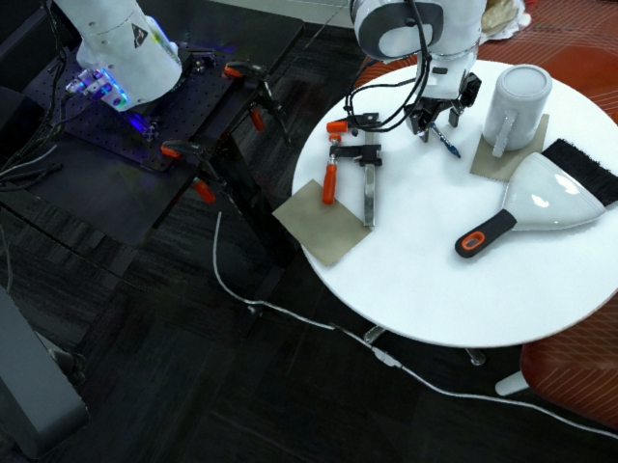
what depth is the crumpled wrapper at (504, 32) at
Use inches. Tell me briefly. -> About 48.0 inches.
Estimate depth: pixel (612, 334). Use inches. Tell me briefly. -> Approximately 32.2 inches.
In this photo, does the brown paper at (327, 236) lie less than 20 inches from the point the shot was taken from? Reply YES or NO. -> NO
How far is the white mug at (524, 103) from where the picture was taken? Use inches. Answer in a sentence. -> I'd estimate 25.4 inches.
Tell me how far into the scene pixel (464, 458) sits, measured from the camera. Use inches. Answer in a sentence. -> It's roughly 45.7 inches from the lens.
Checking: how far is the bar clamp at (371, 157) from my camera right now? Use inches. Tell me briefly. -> Roughly 30.6 inches from the viewpoint.
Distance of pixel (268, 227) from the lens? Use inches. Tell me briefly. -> Around 49.4 inches.
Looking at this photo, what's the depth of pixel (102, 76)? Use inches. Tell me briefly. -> Looks like 29.7 inches.
